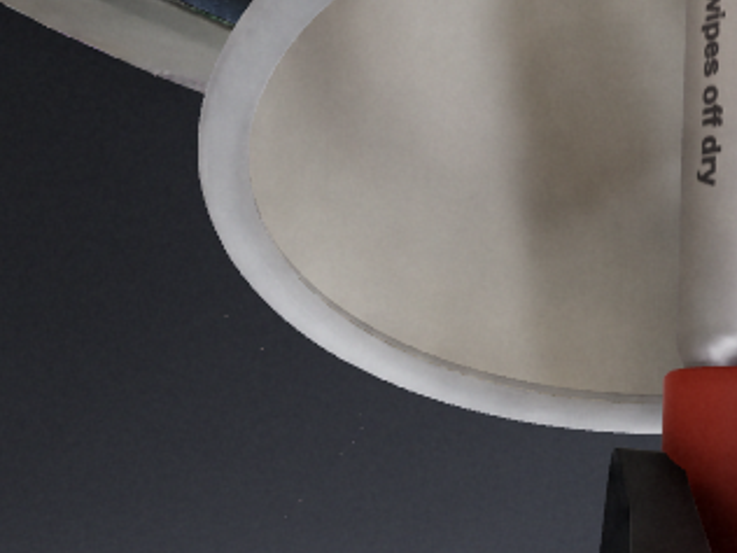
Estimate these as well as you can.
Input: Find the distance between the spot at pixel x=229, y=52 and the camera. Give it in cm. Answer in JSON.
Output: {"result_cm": 14.1}
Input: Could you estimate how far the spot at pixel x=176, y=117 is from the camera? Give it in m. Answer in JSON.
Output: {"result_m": 0.361}
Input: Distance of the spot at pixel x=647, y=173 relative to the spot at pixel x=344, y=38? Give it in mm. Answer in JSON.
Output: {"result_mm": 40}
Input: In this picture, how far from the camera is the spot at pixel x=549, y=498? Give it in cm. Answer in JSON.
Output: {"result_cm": 50.6}
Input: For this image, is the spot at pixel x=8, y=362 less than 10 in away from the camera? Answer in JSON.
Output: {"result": false}
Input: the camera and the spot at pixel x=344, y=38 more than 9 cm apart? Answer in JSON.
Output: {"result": true}
